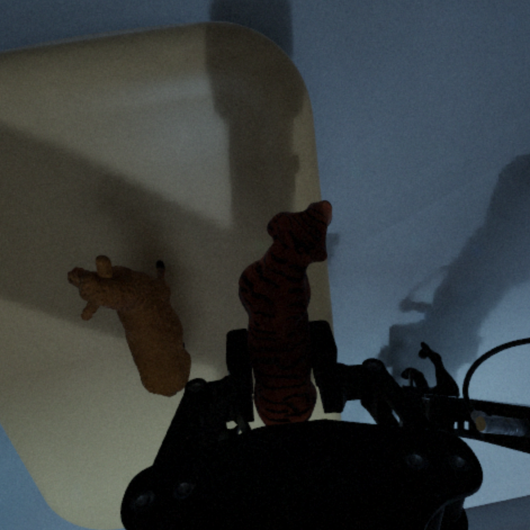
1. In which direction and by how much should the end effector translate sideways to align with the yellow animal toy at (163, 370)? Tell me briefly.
It comes to 0.055 m left.
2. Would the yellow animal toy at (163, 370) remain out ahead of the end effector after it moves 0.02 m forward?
yes
